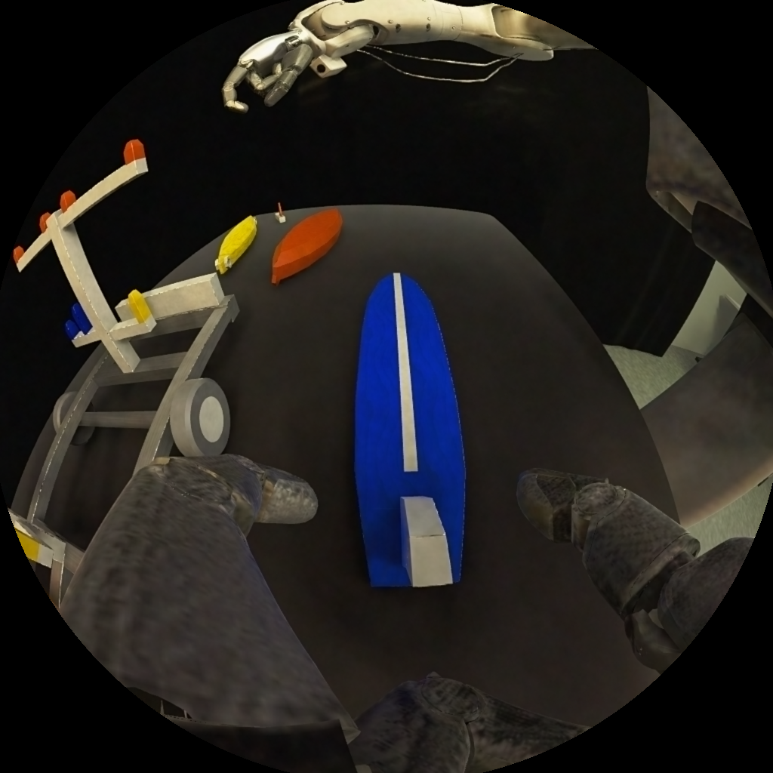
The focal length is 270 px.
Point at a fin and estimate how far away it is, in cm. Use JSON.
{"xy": [417, 554], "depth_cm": 6.0}
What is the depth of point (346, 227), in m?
0.400
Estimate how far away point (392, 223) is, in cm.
41.3
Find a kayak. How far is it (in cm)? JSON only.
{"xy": [236, 246], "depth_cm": 31.0}
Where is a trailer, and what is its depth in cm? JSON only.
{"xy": [184, 422], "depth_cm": 10.2}
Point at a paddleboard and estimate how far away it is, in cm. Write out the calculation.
Pixel: (407, 411)
Edges: (354, 429), (460, 429)
Apparent size = 460 - 354 = 106 px
Actual size ~ 5.2 cm
Depth = focal length * actual size / apparent size = 270 * 5.2 / 106 = 13.2 cm
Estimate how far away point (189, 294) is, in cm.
16.0
